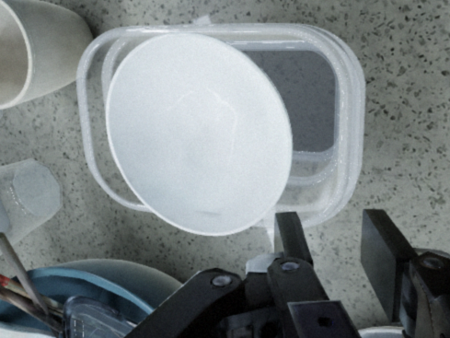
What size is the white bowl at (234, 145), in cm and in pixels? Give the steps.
Actual size ≈ 13.3 cm
Edge pixels: (152, 37), (247, 228)
Size in the image = sqrt((247 - 152)^2 + (228 - 37)^2) = 213 px
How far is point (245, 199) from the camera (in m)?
0.320
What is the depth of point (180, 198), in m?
0.334
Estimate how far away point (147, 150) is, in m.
0.341
